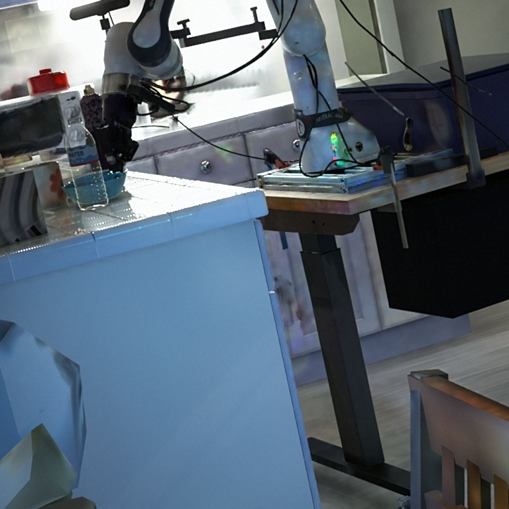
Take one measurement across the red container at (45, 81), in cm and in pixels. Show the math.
Real size ≈ 12.7 cm
Edges: (27, 85), (67, 77)
Apparent size = √((67 - 27)² + (85 - 77)²) = 41 px
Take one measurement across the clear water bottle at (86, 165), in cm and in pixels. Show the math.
Real size ≈ 6.2 cm
Edges: (70, 169), (100, 163)
Apparent size = √((100 - 70)² + (169 - 163)²) = 31 px
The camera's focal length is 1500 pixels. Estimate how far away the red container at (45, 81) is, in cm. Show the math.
Depth = focal length · real size / apparent size = 1500 · 12.7 / 41 = 464.6 cm
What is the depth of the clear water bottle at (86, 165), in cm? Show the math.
Depth = focal length · real size / apparent size = 1500 · 6.2 / 31 = 300.0 cm
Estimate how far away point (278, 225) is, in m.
3.76
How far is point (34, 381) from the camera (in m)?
1.52
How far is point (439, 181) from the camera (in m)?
3.53
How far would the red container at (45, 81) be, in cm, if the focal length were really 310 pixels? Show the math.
Depth = focal length · real size / apparent size = 310 · 12.7 / 41 = 96.0 cm
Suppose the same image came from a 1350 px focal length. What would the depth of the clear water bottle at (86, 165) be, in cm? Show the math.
Depth = focal length · real size / apparent size = 1350 · 6.2 / 31 = 270.0 cm
